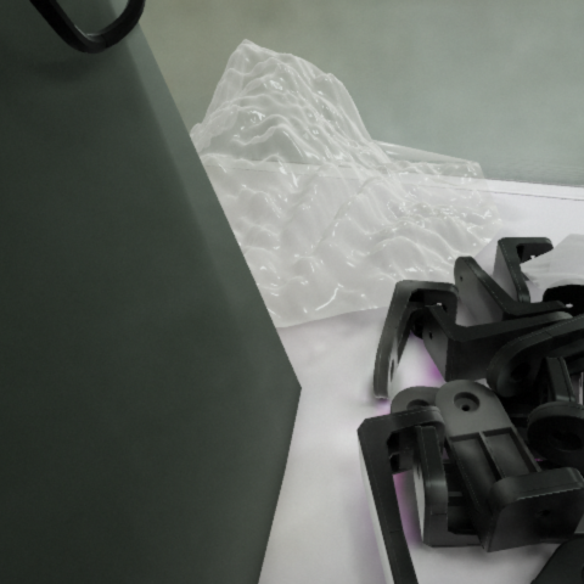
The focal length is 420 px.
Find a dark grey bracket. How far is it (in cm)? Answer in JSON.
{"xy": [518, 484], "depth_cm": 14.7}
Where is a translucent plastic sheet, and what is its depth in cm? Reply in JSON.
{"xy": [568, 258], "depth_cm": 28.2}
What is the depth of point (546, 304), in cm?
25.6
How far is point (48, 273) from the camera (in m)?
0.093
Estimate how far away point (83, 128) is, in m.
0.116
